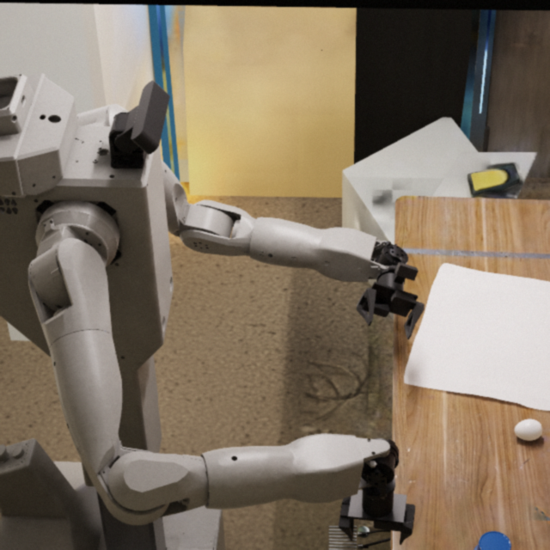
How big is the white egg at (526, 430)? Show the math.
Actual size ≈ 5.6 cm
Edge pixels: (514, 430), (542, 430)
Size in the image = 542 − 514 = 28 px
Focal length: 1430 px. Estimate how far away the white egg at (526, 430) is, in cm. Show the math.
Distance from the camera = focal length × actual size / size in the image = 1430 × 5.6 / 28 = 286.0 cm
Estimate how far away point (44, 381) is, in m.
4.400
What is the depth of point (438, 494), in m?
2.920
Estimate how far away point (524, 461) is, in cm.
298.1
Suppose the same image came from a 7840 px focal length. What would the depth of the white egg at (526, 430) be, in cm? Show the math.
Distance from the camera = focal length × actual size / size in the image = 7840 × 5.6 / 28 = 1568.0 cm
